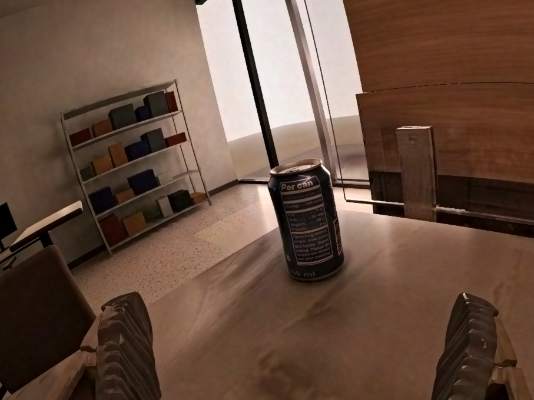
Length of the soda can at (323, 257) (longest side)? Approximately 5.1 inches
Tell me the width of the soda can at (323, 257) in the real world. Approximately 2.4 inches
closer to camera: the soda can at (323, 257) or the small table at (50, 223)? The soda can
